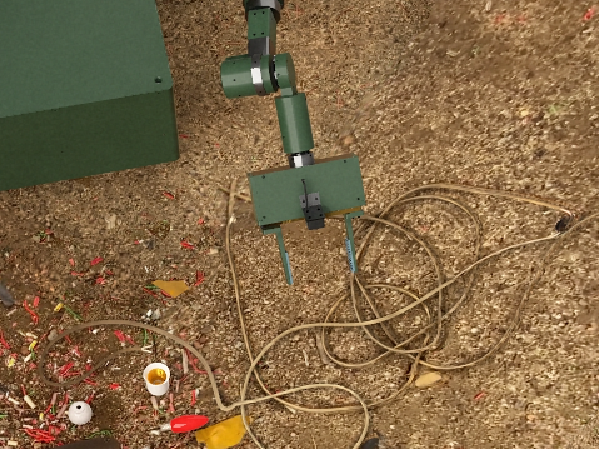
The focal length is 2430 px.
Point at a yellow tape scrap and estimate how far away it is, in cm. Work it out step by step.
Location: (230, 435)
Opposite edges: (204, 442), (245, 427)
Size in the image = √((245 − 204)² + (442 − 427)²) = 44 px
True size ≈ 6.4 cm
Depth = focal length × true size ÷ size in the image = 2430 × 6.4 ÷ 44 = 353.5 cm
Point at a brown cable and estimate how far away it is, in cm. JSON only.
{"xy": [567, 221], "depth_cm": 380.8}
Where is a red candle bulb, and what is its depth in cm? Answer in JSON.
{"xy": [183, 420], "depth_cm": 358.6}
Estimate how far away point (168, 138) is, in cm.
373.6
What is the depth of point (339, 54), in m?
3.990
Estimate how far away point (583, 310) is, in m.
3.735
